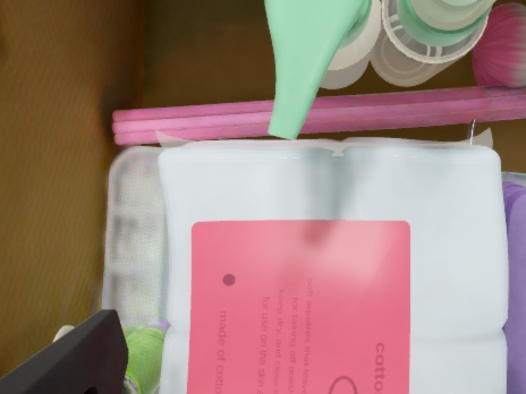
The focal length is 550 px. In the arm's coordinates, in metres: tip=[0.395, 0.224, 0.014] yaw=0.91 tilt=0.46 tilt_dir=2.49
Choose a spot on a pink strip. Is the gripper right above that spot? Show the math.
Pink strip: pixel (328, 110)
Spot straight below the gripper: (336, 279)
Error right in the picture: about -0.003 m
Error up in the picture: about 0.047 m
Picture right, in the arm's axes = (cos(yaw), sin(yaw)) = (cos(0.91), sin(0.91)) = (0.614, 0.790)
Picture up, in the arm's axes = (-sin(yaw), cos(yaw)) = (-0.790, 0.614)
Move = error right * picture right + error up * picture up = -0.003 * (0.614, 0.790) + 0.047 * (-0.790, 0.614) = (-0.039, 0.026) m
Target = tip + move = (0.395, 0.224) + (-0.039, 0.026) = (0.356, 0.250) m
Length of the move = sqrt((-0.039)^2 + 0.026^2) = 0.047 m
Lined up (within 0.02 m)? 0.047 >= 0.02, so no
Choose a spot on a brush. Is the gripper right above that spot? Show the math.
Brush: pixel (519, 46)
Spot straight below the gripper: (336, 279)
Error right in the picture: about 0.062 m
Error up in the picture: about 0.067 m
Picture right, in the arm's axes = (cos(yaw), sin(yaw)) = (cos(0.91), sin(0.91)) = (0.614, 0.790)
Picture up, in the arm's axes = (-sin(yaw), cos(yaw)) = (-0.790, 0.614)
Move = error right * picture right + error up * picture up = 0.062 * (0.614, 0.790) + 0.067 * (-0.790, 0.614) = (-0.015, 0.090) m
Target = tip + move = (0.395, 0.224) + (-0.015, 0.090) = (0.380, 0.314) m
Length of the move = sqrt((-0.015)^2 + 0.090^2) = 0.091 m
Lined up (within 0.02 m)? 0.091 >= 0.02, so no
